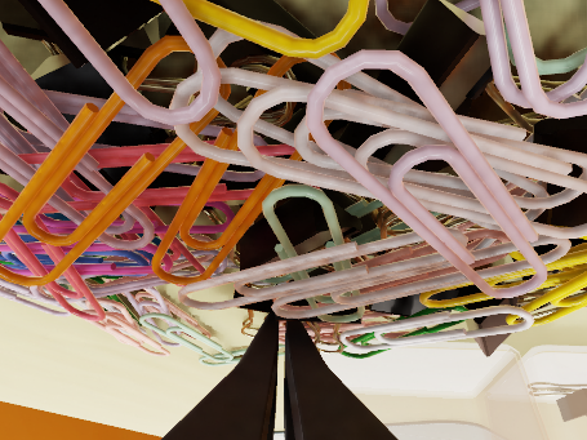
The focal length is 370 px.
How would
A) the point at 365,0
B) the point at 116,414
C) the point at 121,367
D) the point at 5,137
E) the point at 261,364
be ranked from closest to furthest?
1. the point at 365,0
2. the point at 5,137
3. the point at 261,364
4. the point at 121,367
5. the point at 116,414

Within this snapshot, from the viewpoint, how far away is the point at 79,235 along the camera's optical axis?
0.170ft

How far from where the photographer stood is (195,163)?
0.215ft

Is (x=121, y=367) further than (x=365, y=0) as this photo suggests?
Yes

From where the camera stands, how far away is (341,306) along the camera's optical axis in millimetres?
71

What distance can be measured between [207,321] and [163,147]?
97mm

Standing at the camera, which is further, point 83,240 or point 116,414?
point 116,414

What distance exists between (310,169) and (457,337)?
6.6 cm

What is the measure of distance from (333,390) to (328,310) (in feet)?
0.046

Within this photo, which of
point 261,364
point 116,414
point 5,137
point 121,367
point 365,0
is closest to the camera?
point 365,0

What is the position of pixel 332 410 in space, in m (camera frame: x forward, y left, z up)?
(0.063, -0.006, -0.032)

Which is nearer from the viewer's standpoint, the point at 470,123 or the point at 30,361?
the point at 470,123

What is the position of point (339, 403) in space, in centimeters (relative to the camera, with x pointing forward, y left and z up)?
(6.5, -0.8, -3.1)

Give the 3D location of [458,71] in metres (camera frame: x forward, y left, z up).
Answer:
(0.038, -0.017, 0.015)

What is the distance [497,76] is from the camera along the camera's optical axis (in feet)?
0.116

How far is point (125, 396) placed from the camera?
0.787ft

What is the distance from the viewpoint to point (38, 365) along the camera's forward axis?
0.645 feet

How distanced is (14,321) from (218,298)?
9.2cm

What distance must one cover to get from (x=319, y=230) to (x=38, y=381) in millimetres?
249

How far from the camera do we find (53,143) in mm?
44

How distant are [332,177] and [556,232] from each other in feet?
0.107

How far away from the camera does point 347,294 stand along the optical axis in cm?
7.1

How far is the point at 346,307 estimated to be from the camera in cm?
7.1
